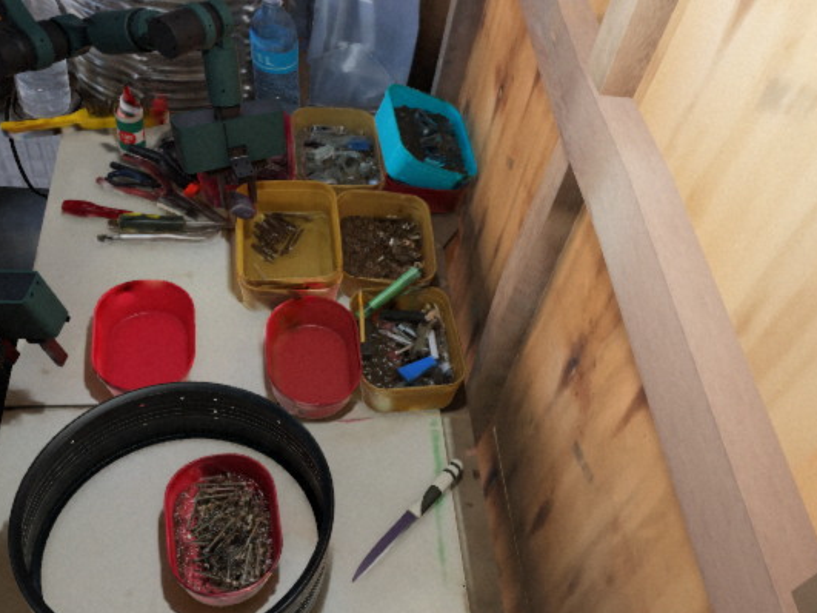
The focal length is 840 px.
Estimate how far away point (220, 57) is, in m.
1.134
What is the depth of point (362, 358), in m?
1.308
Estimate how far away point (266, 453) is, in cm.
119.7
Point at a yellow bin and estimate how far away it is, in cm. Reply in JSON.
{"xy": [420, 211], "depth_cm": 149.8}
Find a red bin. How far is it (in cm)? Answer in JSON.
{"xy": [180, 478], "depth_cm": 109.6}
